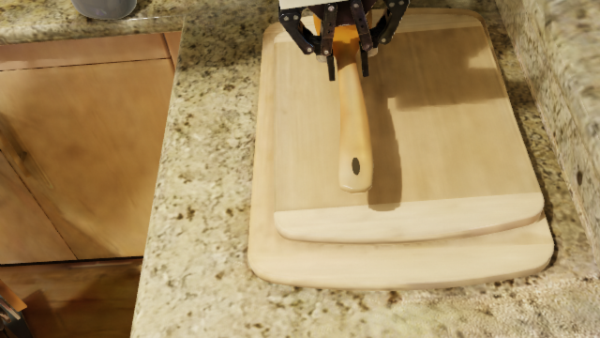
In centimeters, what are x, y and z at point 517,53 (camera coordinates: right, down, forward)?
(29.6, -15.6, 81.2)

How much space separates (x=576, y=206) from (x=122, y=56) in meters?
0.764

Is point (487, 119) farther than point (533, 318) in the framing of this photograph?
Yes

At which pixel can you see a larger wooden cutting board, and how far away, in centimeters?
(504,251), 61.2 centimeters

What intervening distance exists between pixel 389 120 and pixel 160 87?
0.539 m

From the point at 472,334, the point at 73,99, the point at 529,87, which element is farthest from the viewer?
the point at 73,99

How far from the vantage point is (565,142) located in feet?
2.199

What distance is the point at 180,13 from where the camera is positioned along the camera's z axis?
94.6 centimetres

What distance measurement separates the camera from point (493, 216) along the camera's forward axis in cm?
61.8

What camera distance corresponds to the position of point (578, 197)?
645 millimetres

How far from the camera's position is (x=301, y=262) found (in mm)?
623

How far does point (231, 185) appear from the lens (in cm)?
71.6

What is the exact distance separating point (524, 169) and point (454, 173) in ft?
0.249

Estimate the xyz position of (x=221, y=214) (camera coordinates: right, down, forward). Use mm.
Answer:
(-90, 53, 690)

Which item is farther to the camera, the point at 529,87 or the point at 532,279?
the point at 529,87

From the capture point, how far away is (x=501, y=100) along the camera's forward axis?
2.366ft

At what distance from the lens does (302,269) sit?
61.7 cm

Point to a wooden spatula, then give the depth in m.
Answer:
(354, 133), 0.614 m

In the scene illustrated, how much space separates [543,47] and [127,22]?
24.46 inches
